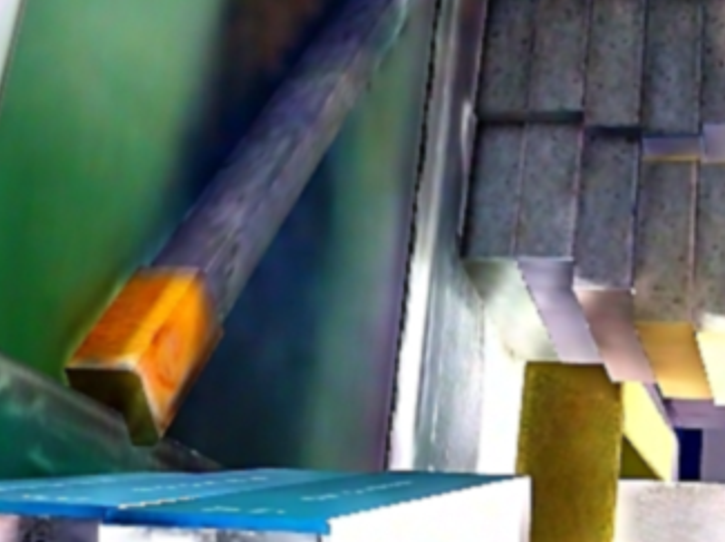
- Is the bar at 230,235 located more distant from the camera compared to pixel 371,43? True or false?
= false
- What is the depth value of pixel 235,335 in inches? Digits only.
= 21.5
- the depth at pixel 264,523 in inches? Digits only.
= 9.5
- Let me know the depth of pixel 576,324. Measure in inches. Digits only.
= 36.2
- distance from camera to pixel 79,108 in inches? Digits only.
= 17.1
